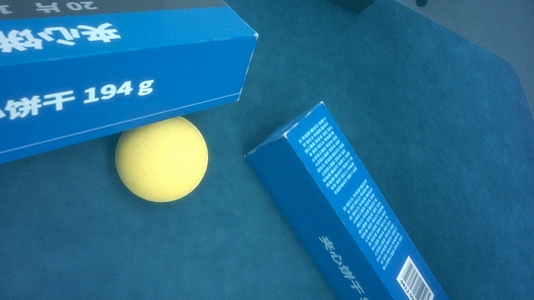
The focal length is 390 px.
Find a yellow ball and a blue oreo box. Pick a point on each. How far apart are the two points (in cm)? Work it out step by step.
Yellow ball: pixel (167, 158), depth: about 19.4 cm
Blue oreo box: pixel (356, 222), depth: about 24.7 cm
Difference across the image: about 11.5 cm
Depth difference = 24.7 - 19.4 = 5.3 cm
Straight-line distance = sqrt(difference across the image^2 + depth difference^2) = sqrt(11.5^2 + 5.3^2) = 12.7 cm
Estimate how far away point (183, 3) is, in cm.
19.9
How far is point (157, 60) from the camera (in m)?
0.17
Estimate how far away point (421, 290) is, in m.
0.26
